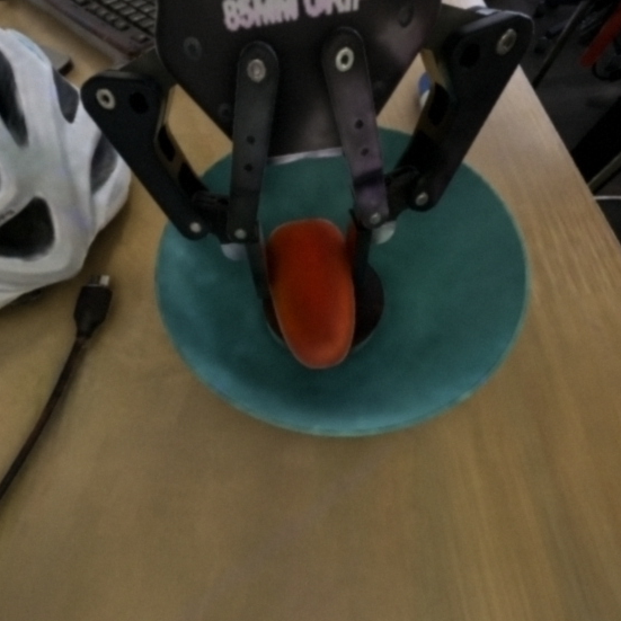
Please report the distance between the lens and the orange-red rounded block at [327, 328]. (Unit: inches)
Answer: Approx. 5.6 in
Estimate how far from the lens the black cable at [85, 315] is. (Unit: inches)
Answer: Approx. 7.3 in
How far is the point at [222, 307] from where the picture was taken, in inches?
Answer: Approx. 7.3 in
Find the distance between the orange-red rounded block at [327, 328] and the point at [197, 333]. (Unit: inches)
Answer: Approx. 2.7 in
Quick one: depth of the point at [433, 457], in inches?
Answer: Approx. 6.5 in
Using depth, how far is the point at [222, 307] from the point at [543, 120], in inches?
Answer: Approx. 12.3 in
Give me the difference in range between the point at [571, 174] and the point at [472, 296], the first being farther. (Unit: inches)
Answer: Approx. 3.6 in
The point at [61, 597] — depth, in inches?
Answer: Approx. 5.1 in
